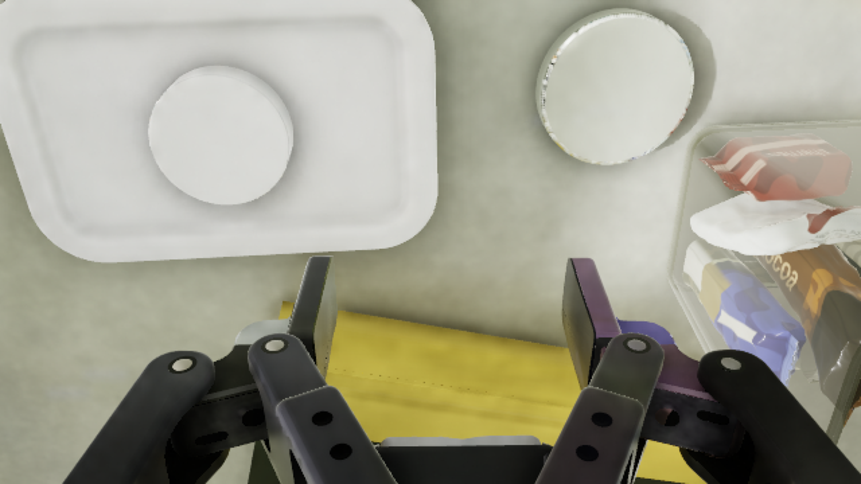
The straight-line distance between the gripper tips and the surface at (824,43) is 20.9 centimetres.
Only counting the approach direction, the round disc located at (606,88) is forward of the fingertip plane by 10.9 centimetres.
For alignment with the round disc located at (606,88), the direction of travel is right.
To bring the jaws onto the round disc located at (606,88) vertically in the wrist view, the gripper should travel 2.5 centimetres up.
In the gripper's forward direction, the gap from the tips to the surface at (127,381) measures 10.6 centimetres.
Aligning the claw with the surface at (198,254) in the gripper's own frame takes 10.2 centimetres to the left and 3.6 centimetres down.
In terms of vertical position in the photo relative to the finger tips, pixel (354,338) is further down.
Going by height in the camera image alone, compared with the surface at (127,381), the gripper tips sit higher.
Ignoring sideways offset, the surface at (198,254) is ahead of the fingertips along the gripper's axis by 7.8 centimetres.
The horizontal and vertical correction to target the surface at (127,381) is 16.2 centimetres to the left and 12.7 centimetres down.
